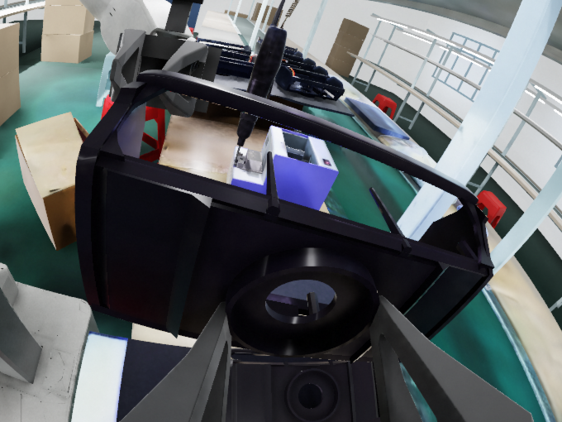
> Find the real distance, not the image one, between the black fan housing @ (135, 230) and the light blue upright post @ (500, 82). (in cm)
42.3 cm
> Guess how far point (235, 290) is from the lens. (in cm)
9.7 cm
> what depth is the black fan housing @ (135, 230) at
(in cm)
9.0 cm
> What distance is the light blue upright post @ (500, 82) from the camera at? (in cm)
28.5 cm
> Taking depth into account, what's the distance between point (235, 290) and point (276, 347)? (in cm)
4.6 cm
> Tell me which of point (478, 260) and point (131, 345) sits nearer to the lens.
point (478, 260)
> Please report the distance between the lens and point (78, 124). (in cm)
132.9 cm
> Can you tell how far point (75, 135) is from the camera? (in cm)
121.9 cm
